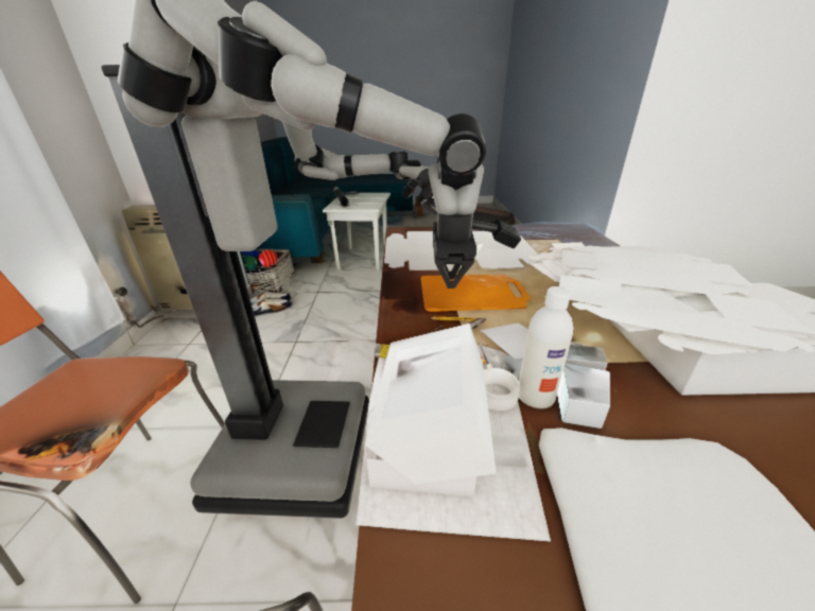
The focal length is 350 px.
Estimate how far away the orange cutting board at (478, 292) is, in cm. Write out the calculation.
Real size: about 24.0 cm
Opposite edges: (422, 294), (526, 291)
Size in the image = sqrt((526 - 422)^2 + (294 - 291)^2) = 104 px
Distance from the camera = focal length * real size / size in the image = 350 * 24.0 / 104 = 80.8 cm
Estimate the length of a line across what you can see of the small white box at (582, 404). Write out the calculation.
Real size: about 8.4 cm
Opposite edges: (578, 425), (589, 368)
Size in the image = sqrt((589 - 578)^2 + (425 - 368)^2) = 58 px
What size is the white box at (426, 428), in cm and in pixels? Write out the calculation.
Real size: about 19.7 cm
Opposite edges: (415, 336), (434, 493)
Size in the image = sqrt((434 - 415)^2 + (493 - 336)^2) = 158 px
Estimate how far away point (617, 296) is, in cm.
57.3
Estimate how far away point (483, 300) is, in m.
0.772
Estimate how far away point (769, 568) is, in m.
0.311
